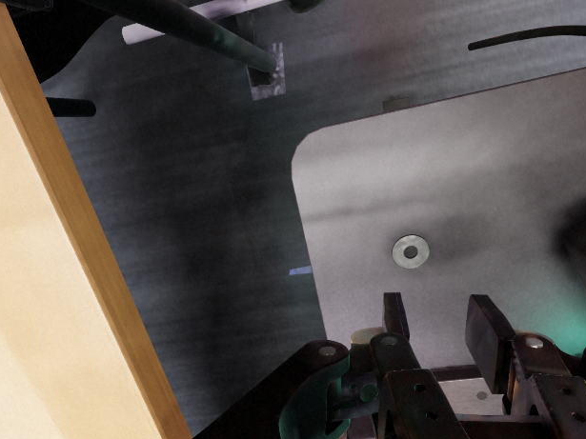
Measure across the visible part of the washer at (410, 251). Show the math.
Real size: about 2.0 cm
Edges: (391, 251), (429, 251)
Size in the image = 429 - 391 = 38 px
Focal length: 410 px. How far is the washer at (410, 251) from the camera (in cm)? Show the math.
Depth = focal length * real size / size in the image = 410 * 2.0 / 38 = 21.6 cm
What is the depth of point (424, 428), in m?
0.08
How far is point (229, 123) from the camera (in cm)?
100.9
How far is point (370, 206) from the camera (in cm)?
21.3
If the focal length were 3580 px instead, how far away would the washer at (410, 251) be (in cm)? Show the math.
Depth = focal length * real size / size in the image = 3580 * 2.0 / 38 = 188.4 cm
